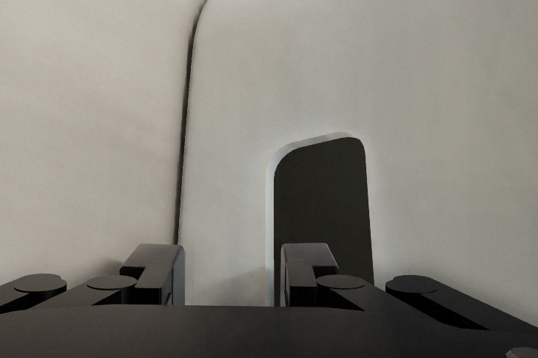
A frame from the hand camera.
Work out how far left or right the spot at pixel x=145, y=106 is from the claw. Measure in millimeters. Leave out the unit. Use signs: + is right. -19
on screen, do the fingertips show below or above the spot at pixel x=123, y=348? above
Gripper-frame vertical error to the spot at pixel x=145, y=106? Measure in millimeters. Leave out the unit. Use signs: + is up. +32
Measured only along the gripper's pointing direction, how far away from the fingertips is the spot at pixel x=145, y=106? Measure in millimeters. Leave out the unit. 20
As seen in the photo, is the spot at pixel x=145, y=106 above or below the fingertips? above
